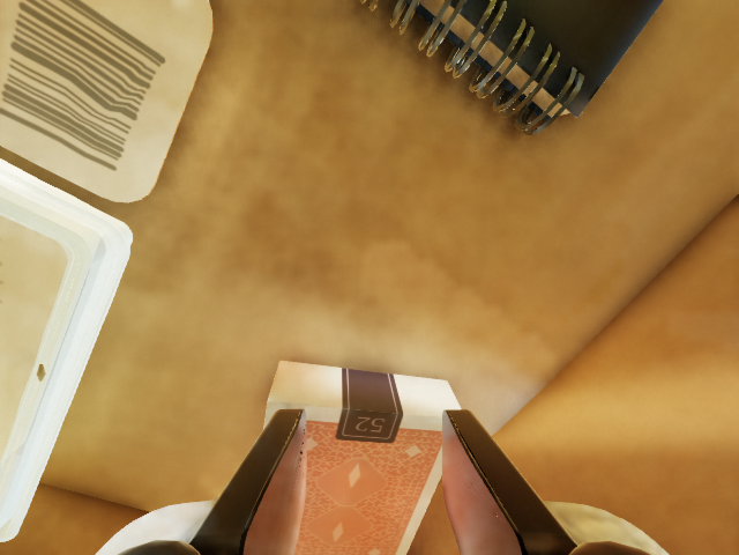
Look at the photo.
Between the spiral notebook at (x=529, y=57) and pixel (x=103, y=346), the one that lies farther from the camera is pixel (x=103, y=346).
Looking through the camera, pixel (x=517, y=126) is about 0.08 m away.
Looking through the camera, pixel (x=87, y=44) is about 0.05 m away.
